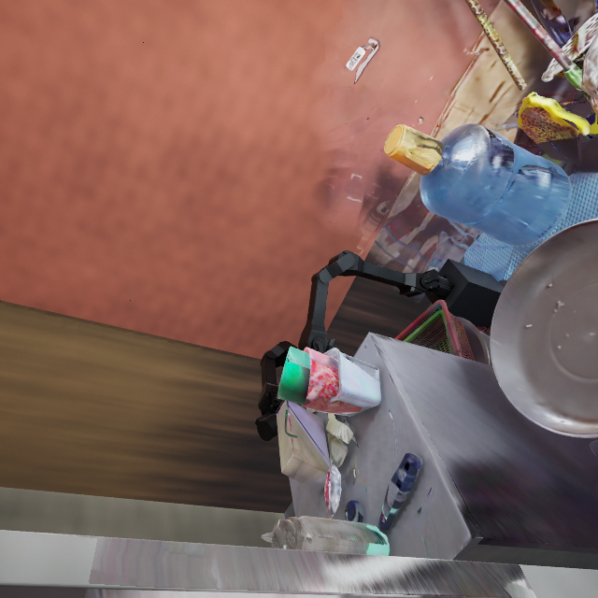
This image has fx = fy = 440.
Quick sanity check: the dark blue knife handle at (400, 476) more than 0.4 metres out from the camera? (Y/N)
Y
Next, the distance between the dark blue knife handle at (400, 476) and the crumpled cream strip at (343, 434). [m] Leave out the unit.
0.191
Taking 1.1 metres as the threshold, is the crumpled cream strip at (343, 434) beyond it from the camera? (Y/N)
N
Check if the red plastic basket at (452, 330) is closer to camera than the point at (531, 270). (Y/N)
N
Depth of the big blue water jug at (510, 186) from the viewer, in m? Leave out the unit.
1.191
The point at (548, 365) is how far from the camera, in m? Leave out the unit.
0.825
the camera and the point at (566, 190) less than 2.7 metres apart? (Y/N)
Y
